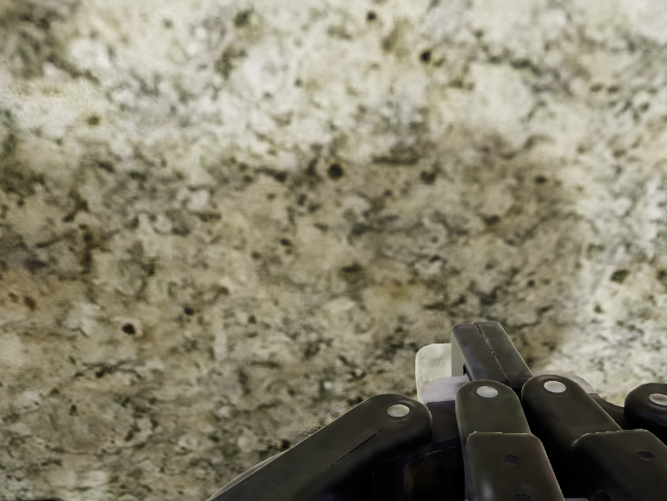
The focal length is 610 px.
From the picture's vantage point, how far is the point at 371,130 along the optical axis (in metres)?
0.24

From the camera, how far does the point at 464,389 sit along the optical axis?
122mm

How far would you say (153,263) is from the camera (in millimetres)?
264

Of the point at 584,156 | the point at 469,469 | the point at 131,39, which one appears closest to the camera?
the point at 469,469

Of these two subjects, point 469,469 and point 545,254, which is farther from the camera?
point 545,254

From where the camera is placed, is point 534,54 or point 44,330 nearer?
point 534,54

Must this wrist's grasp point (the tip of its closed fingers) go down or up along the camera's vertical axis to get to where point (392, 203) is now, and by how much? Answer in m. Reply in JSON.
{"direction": "up", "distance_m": 0.048}

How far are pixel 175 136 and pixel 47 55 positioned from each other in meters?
0.05

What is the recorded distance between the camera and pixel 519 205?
0.823ft

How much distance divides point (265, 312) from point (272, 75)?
105 millimetres

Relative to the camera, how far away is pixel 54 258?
0.26m

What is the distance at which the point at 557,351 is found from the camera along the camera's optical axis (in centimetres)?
28.6

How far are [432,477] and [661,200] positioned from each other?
0.619 ft

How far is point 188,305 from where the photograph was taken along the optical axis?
27.4cm

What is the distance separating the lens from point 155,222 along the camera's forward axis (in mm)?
255

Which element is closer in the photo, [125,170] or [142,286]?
[125,170]

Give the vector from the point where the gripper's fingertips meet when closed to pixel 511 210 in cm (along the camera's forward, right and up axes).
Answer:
(8.5, 3.5, 4.5)

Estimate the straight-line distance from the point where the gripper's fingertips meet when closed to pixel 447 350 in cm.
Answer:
6.6

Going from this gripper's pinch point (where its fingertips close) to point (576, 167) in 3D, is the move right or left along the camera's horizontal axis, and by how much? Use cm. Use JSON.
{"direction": "right", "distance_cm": 5.8}

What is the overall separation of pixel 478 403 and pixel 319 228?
5.86 inches

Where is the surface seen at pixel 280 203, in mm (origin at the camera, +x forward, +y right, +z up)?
(251, -22, 19)

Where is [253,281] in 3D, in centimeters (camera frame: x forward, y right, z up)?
(26.8, -3.5, -1.3)

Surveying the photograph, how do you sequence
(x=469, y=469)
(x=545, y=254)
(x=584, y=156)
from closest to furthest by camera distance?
(x=469, y=469) → (x=584, y=156) → (x=545, y=254)

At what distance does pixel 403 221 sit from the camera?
25.4 centimetres

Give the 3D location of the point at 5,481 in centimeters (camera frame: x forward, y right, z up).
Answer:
(32.7, -17.5, -12.3)

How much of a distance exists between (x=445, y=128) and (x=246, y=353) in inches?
5.38

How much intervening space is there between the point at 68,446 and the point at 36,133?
0.548 ft
